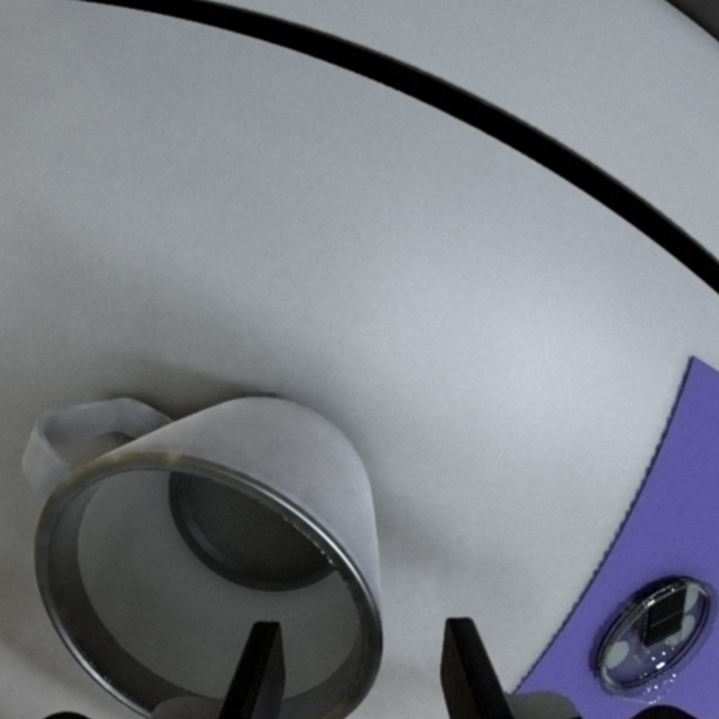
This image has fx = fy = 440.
[request] is the spot at pixel (379, 386) behind the spot at pixel (88, 518) depth-wise
Reply YES or NO.
[reply] YES.
[request] how far the clear mug lid near (623, 669) from the spot at pixel (88, 518)
No need to be exact.
[reply] 27cm.
[request] Please tell me the depth of the spot at pixel (64, 445) as seen from the camera. No need to be exact.
[reply] 18cm.
[request] Compute the depth of the clear mug lid near (623, 669) in camera coordinates. No need to be exact.
[reply] 17cm.
[request] Length of the straight line joining the white mug near (210, 553) and the spot at pixel (64, 445)? No need to be exact.
[reply] 9cm.
[request] Please compute the straight-line distance between the spot at pixel (296, 209) and the spot at pixel (140, 348). No need to be exact.
[reply] 9cm.
